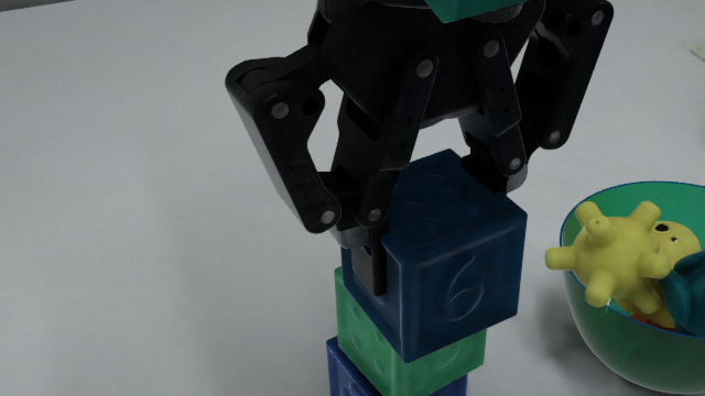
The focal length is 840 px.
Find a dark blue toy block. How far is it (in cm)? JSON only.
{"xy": [477, 251], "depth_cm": 31.2}
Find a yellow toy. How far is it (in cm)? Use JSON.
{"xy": [631, 257], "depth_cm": 48.1}
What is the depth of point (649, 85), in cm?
85.7
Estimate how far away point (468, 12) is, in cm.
15.8
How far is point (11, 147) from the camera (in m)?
0.81
